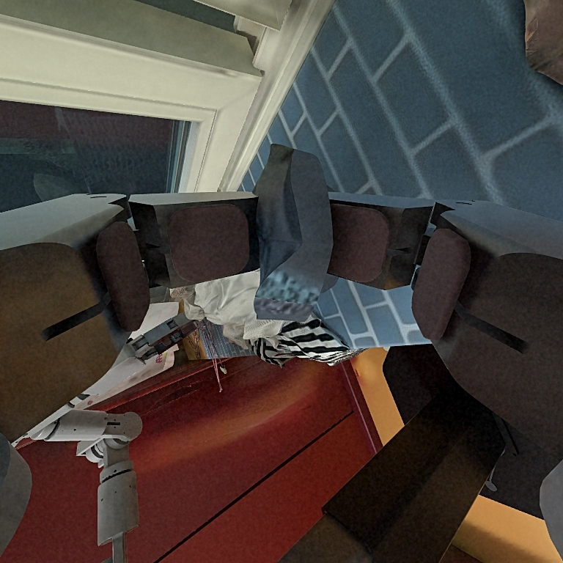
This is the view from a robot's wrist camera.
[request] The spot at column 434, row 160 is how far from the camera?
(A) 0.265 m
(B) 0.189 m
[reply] B
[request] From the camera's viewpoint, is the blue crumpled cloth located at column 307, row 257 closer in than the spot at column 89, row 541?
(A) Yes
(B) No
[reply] A
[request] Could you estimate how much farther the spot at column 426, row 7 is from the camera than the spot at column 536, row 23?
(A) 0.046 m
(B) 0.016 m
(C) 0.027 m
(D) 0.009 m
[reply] A
